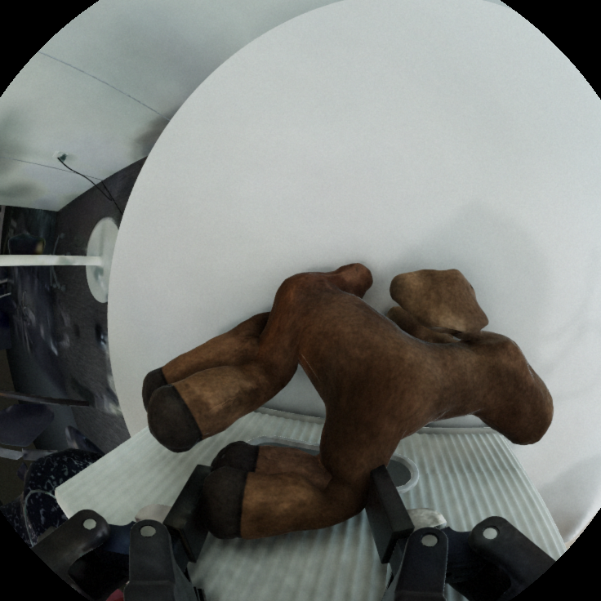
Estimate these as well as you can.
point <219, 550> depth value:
6.1 cm
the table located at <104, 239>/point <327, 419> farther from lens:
the table located at <104, 239>
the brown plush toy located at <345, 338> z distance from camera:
9.9 cm
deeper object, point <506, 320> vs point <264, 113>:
point <264, 113>
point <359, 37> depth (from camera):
13.9 cm
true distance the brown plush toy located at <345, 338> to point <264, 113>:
19.6 cm
